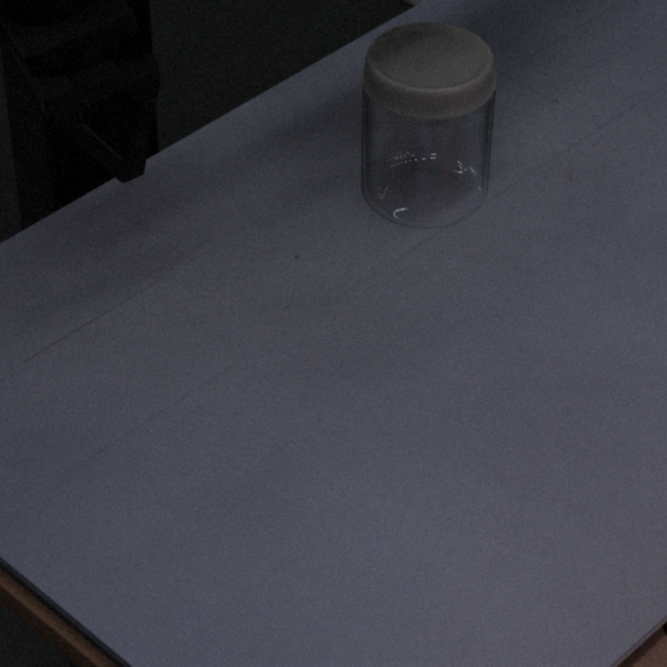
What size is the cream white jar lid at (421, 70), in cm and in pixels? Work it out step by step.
Real span ≈ 8.2 cm
Opposite edges: (364, 70), (495, 70)
Span in pixels = 495 − 364 = 131 px
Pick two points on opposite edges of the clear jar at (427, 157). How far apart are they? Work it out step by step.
Real span ≈ 8.2 cm
Opposite edges: (361, 154), (489, 160)
Span in pixels = √((489 − 361)² + (160 − 154)²) = 128 px
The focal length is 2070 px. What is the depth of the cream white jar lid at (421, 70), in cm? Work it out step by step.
Depth = focal length × real span / span in pixels = 2070 × 8.2 / 131 = 129.6 cm
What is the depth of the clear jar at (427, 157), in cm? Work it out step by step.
Depth = focal length × real span / span in pixels = 2070 × 8.2 / 128 = 132.6 cm
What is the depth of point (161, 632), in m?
1.082
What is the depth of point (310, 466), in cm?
117.5
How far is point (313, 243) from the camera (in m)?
1.328
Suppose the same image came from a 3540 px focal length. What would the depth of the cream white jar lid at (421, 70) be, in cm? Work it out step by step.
Depth = focal length × real span / span in pixels = 3540 × 8.2 / 131 = 221.6 cm
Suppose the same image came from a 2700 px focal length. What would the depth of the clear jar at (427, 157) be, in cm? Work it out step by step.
Depth = focal length × real span / span in pixels = 2700 × 8.2 / 128 = 173.0 cm
